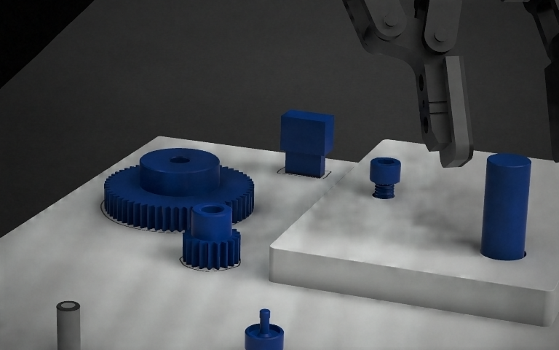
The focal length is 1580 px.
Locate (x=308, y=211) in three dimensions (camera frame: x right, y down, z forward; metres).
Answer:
(0.011, 0.014, 0.619)

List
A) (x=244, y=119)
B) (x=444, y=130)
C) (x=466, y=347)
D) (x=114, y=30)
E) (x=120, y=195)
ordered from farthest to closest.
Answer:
(x=114, y=30) → (x=244, y=119) → (x=120, y=195) → (x=444, y=130) → (x=466, y=347)

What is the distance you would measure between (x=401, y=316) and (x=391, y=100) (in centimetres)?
30.9

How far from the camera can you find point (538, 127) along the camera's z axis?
811 mm

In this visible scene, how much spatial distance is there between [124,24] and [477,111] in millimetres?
275

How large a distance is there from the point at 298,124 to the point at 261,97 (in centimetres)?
15.8

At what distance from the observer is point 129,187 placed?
65.2cm

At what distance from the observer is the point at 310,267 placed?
1.893 ft

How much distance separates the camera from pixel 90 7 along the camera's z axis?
105.5 cm

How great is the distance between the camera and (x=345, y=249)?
58.0cm

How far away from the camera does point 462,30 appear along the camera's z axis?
101.7 cm

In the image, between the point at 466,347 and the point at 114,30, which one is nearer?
the point at 466,347

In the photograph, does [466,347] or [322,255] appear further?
[322,255]

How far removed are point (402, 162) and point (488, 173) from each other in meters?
0.12

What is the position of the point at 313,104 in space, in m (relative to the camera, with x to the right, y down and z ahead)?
(0.018, -0.037, 0.841)

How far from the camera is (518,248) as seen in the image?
1.887 feet

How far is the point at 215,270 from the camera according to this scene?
0.59 metres
